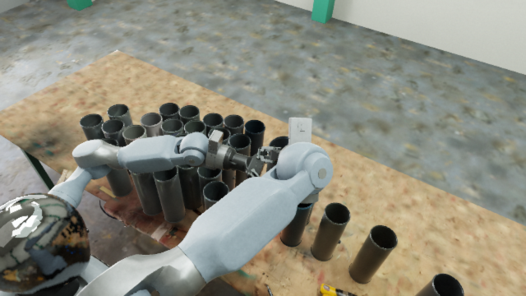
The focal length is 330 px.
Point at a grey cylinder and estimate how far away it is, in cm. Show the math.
Pixel: (338, 220)
Edges: (318, 227), (341, 236)
Span in the image = √((341 − 318)² + (236 − 227)²) = 25 px
Actual span ≈ 8.1 cm
Distance from the camera = focal length × actual span / span in the image = 330 × 8.1 / 25 = 106.9 cm
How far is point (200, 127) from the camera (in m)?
1.391
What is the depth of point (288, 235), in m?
1.239
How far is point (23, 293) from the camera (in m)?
0.575
